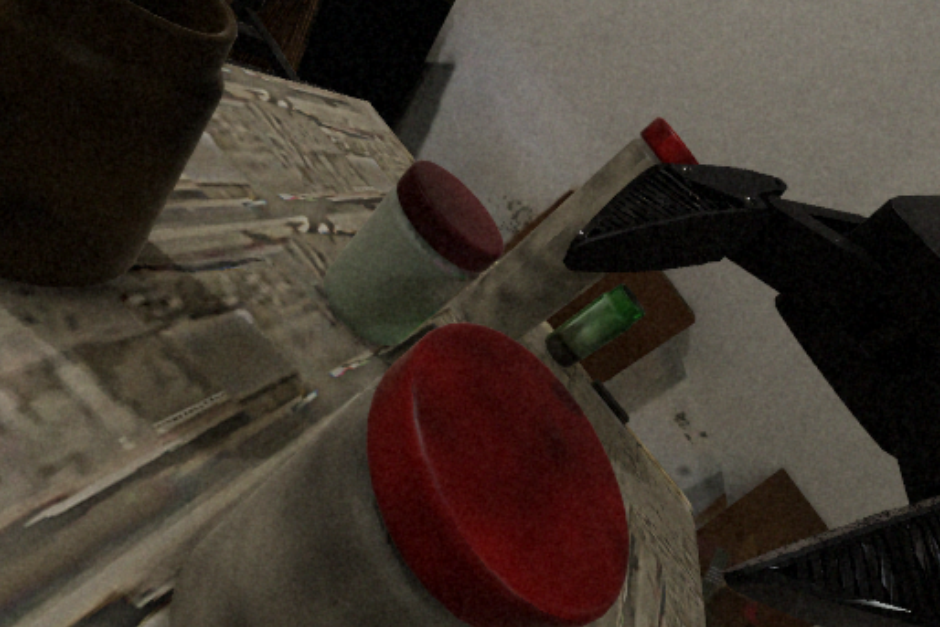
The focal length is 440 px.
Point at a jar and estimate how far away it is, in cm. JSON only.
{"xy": [335, 573], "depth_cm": 11.6}
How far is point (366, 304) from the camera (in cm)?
33.8
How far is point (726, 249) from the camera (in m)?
0.172
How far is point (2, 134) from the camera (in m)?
0.160
